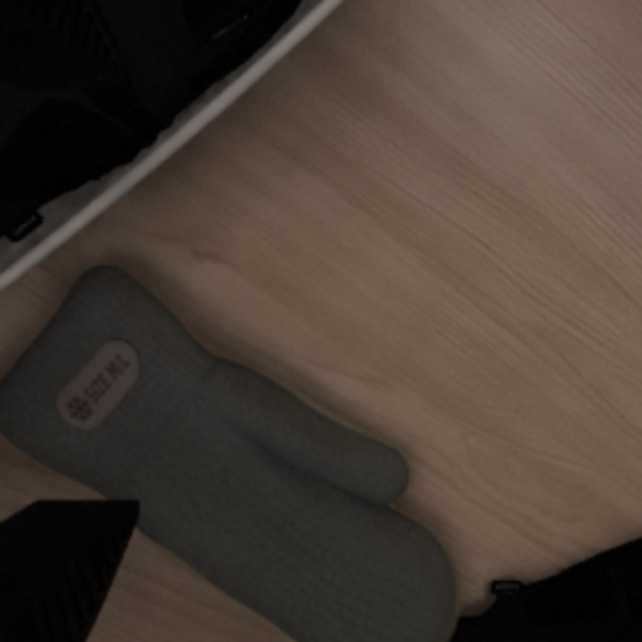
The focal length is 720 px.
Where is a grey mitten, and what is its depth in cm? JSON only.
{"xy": [257, 444], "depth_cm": 29.1}
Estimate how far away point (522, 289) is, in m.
0.330
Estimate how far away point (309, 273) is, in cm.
31.6
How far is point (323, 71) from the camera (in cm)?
30.1
